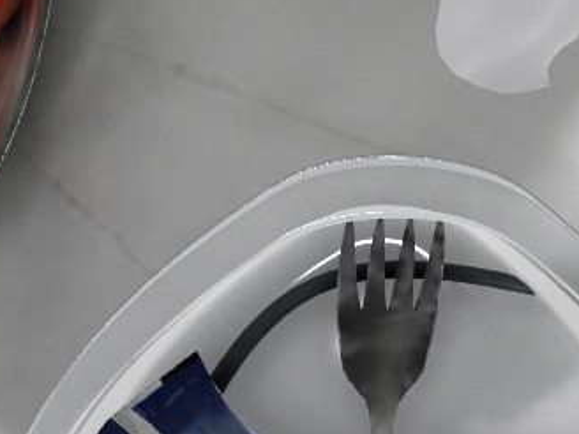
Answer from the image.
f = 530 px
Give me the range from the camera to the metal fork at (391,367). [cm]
13.7 cm

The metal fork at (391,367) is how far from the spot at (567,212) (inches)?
2.5 in

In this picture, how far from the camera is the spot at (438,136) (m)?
0.129 m

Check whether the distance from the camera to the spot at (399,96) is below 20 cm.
yep

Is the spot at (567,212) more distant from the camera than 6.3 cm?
yep

